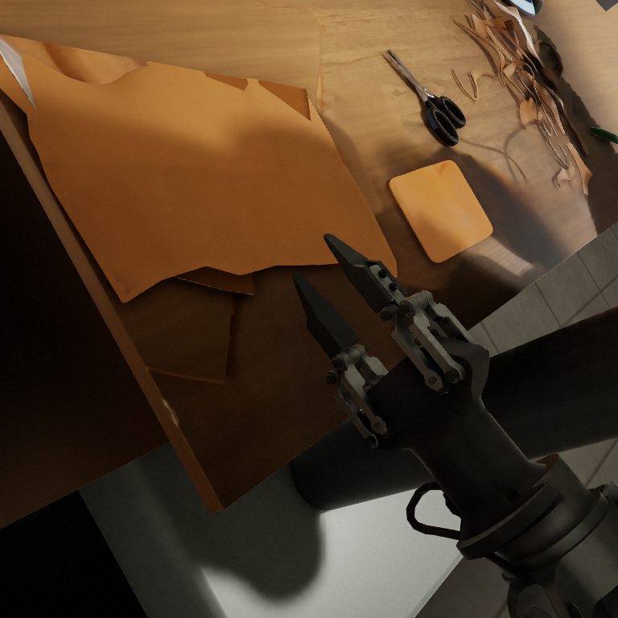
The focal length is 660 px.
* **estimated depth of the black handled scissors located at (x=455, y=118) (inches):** 29.3
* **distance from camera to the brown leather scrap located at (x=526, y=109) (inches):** 35.0
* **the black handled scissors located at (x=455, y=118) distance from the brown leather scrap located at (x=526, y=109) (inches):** 7.9
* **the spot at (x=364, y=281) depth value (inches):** 15.3
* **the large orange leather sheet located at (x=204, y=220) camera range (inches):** 18.3
